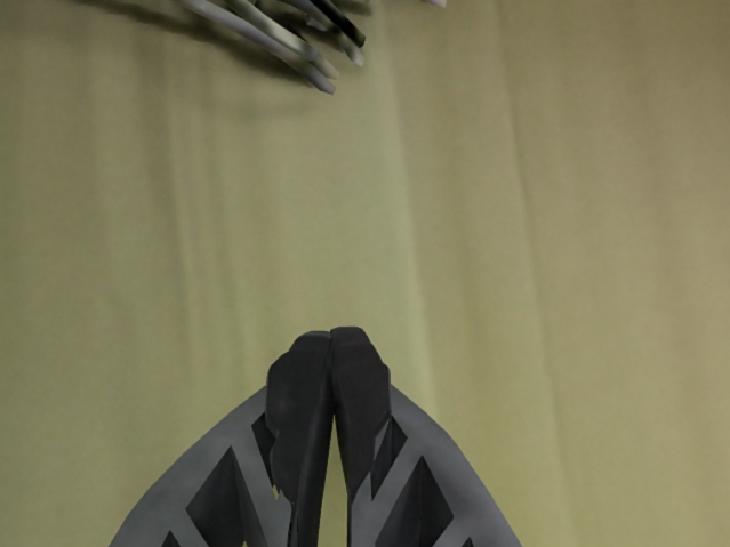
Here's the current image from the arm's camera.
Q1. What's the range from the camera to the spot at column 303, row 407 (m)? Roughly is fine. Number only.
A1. 0.12

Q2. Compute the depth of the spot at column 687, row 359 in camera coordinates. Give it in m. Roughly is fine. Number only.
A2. 0.23

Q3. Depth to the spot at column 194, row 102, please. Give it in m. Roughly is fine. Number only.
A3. 0.23

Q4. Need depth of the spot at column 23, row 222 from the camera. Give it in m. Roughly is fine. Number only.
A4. 0.21

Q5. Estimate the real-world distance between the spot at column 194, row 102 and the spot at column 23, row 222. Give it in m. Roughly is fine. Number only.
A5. 0.04

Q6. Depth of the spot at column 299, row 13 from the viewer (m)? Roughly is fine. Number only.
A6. 0.24

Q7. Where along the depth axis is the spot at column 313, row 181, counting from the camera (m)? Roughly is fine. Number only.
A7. 0.23

